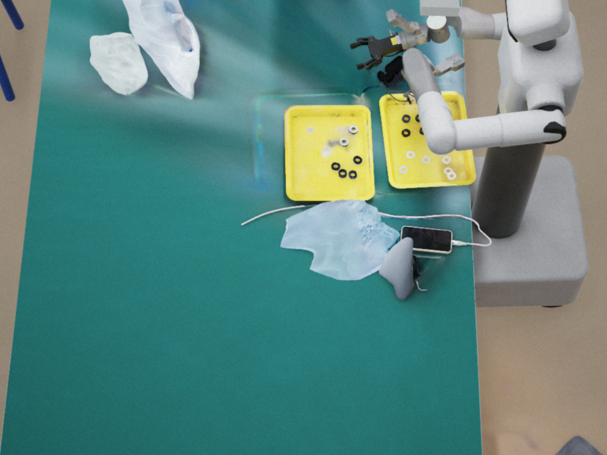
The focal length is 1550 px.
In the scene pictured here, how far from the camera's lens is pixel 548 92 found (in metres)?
4.197

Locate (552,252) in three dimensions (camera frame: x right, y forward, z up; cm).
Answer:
(81.5, 505.9, -8.2)

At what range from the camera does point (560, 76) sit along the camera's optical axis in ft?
13.821

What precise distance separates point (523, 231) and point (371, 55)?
2.834ft

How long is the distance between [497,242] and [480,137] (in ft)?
3.180

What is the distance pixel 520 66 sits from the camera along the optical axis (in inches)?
166.20

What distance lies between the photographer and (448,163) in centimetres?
464.0

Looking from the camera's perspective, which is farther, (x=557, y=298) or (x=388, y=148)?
(x=557, y=298)

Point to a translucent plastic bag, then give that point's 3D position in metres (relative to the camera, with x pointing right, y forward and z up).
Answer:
[347, 240], at (0.128, 4.478, -0.039)

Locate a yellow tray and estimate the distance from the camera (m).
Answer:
[310, 160], 4.632 m

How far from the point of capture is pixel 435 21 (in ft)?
15.072

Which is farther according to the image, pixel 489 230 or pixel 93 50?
pixel 489 230

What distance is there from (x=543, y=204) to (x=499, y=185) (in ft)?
1.317

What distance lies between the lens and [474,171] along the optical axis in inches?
181.02

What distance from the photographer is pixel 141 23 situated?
467.5 centimetres

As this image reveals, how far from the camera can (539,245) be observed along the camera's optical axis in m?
5.071

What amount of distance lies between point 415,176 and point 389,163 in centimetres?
8.8

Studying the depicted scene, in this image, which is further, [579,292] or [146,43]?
[579,292]

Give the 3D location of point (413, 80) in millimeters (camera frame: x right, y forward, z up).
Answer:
(308, 4325, 411)
